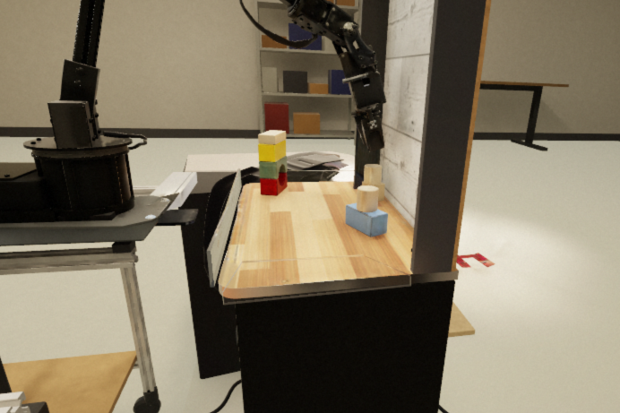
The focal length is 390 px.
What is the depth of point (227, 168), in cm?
104.2
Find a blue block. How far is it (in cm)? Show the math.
Pixel: (358, 221)
Endpoints: (345, 216), (387, 226)
Apparent size = sqrt((387 - 345)^2 + (226 - 216)^2) = 43 px
Actual size ≈ 6.2 cm
Depth = focal length * actual size / apparent size = 390 * 6.2 / 43 = 56.2 cm
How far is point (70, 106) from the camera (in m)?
0.410
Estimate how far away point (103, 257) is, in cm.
46.2
